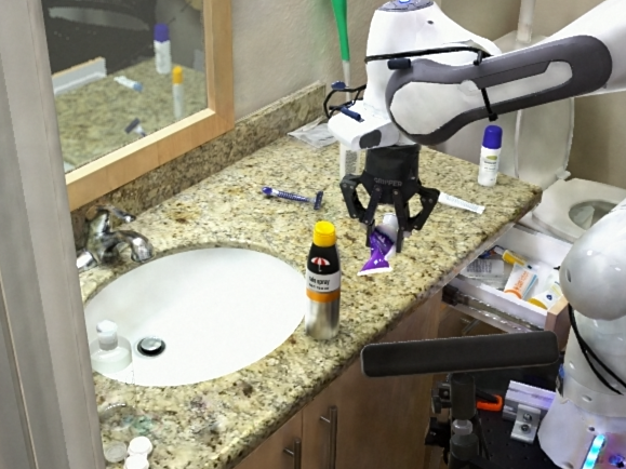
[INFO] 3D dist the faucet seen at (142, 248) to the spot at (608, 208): 1.67 m
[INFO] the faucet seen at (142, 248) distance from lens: 1.53 m
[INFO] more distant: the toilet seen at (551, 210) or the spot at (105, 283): The toilet seen at (551, 210)
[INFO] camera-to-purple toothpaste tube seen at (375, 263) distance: 1.25 m
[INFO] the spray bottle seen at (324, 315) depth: 1.42 m
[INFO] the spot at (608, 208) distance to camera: 2.74 m
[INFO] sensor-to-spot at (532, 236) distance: 1.86 m
